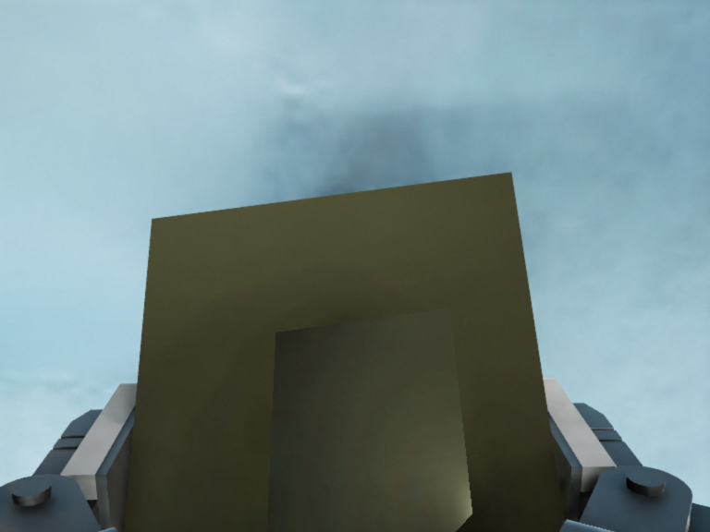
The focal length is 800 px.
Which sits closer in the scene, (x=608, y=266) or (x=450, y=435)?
(x=450, y=435)

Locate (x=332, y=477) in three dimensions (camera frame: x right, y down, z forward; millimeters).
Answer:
(-4, 33, 124)

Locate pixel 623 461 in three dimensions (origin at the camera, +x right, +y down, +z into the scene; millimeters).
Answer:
(42, 31, 125)

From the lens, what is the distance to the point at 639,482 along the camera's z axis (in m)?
0.106

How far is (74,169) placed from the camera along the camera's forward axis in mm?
207

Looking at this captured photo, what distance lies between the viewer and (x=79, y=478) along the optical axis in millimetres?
113

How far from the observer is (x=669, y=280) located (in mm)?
227

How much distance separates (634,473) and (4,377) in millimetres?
206

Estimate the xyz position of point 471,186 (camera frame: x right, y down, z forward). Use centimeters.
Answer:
(2.1, -1.4, 14.3)

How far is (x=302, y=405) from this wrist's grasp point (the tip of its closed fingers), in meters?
0.026

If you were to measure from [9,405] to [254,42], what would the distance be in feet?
0.490

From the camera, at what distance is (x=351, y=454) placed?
125 mm

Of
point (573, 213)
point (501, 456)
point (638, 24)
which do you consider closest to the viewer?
point (501, 456)

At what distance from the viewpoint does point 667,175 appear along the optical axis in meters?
0.207

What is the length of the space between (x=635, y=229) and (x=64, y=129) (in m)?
0.153

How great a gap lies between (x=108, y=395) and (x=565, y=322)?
0.475 feet

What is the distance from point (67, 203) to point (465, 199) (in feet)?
0.394

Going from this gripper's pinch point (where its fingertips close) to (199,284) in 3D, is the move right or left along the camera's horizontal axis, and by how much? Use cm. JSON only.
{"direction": "left", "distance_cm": 2.4}

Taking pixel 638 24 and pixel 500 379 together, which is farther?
pixel 638 24

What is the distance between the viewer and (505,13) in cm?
18.3

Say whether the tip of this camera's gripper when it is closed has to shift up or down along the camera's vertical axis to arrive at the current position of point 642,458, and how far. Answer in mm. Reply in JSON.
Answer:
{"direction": "down", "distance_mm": 35}

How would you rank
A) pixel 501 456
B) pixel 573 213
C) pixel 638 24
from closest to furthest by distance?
pixel 501 456 < pixel 638 24 < pixel 573 213

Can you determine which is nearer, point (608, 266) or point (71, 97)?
point (71, 97)

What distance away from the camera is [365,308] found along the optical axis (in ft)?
0.442

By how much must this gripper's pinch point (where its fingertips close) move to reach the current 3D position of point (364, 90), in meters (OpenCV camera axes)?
(0.005, -0.074, 0.041)

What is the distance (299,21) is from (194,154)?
0.045 metres

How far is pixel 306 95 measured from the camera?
19.5 centimetres
